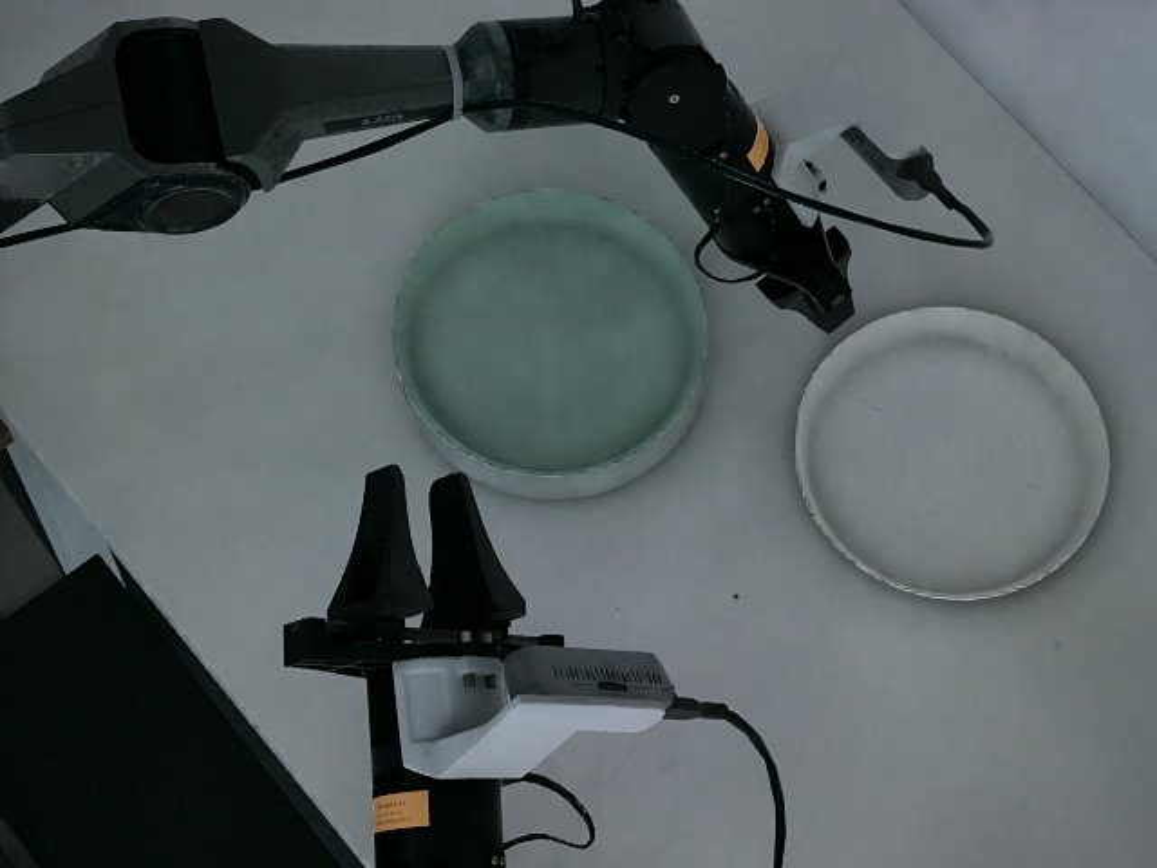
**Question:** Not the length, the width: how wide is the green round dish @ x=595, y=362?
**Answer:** 0.18 meters.

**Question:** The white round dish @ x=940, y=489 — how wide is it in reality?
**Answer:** 0.18 meters.

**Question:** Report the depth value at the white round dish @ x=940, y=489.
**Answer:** 1.61 meters.

